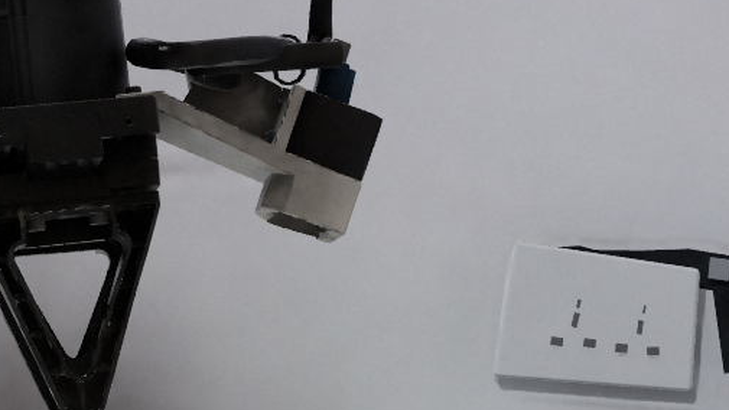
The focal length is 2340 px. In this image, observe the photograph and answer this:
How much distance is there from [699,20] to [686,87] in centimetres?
3.9

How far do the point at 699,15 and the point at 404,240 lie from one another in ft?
0.702

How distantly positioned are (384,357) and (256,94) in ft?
1.716

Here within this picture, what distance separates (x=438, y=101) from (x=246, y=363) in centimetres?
18.5

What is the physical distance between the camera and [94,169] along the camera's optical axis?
2.593 ft

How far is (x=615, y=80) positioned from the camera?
1339mm

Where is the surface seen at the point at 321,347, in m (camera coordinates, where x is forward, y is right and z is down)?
(1.331, -0.025, 0.081)

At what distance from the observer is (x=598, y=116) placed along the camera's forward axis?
1.339m

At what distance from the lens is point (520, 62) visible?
1338 millimetres

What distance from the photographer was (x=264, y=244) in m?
1.332

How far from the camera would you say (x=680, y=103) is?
1.340 metres

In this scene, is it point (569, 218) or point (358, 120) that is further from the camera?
point (569, 218)

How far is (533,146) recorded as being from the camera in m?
1.337

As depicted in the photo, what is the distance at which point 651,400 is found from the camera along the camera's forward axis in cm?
133.5

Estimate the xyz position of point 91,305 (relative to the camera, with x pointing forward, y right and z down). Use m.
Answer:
(1.328, -0.154, 0.057)

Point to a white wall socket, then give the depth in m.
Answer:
(611, 309), 1.326 m
